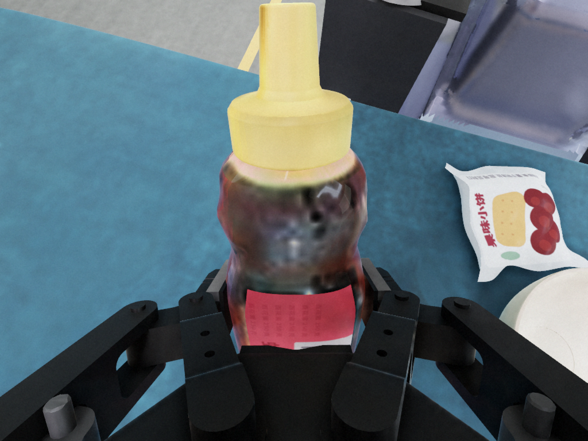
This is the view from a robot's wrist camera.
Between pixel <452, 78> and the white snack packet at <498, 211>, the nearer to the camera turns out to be the white snack packet at <498, 211>.
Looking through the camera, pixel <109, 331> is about 92 millimeters away.
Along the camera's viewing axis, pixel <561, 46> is 347 millimeters out.
